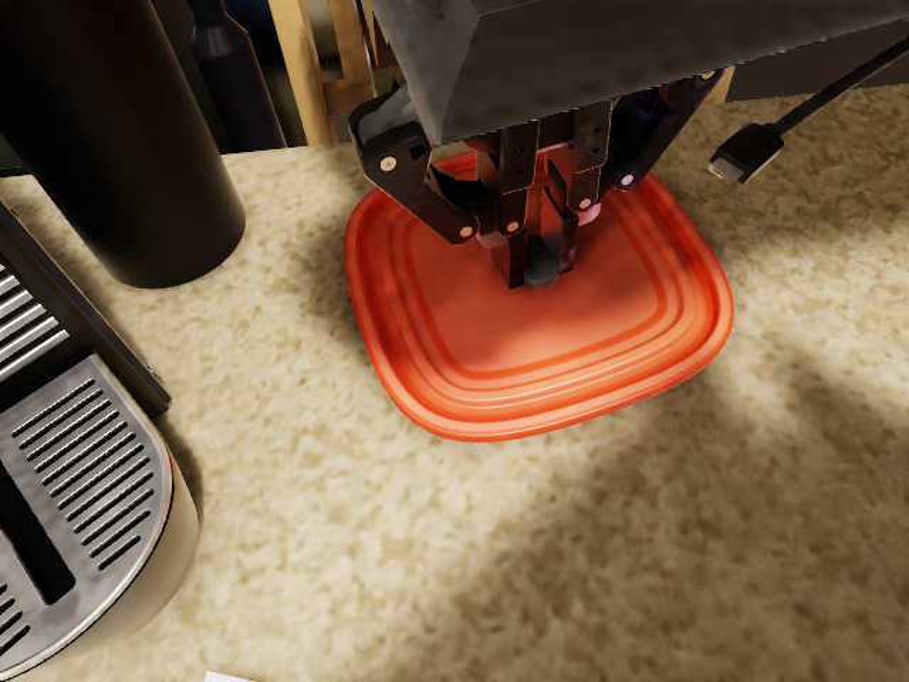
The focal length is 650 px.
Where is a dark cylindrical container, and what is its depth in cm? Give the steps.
Location: (253, 130)
Edge pixels: (205, 84), (259, 66)
Size in pixels = √((259 − 205)² + (84 − 66)²) = 57 px
Physical size ≈ 5.1 cm
Depth = focal length × physical size / size in pixels = 650 × 5.1 / 57 = 58.2 cm
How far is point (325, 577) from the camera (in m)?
0.23
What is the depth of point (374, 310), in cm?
28.9
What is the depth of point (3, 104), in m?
0.23
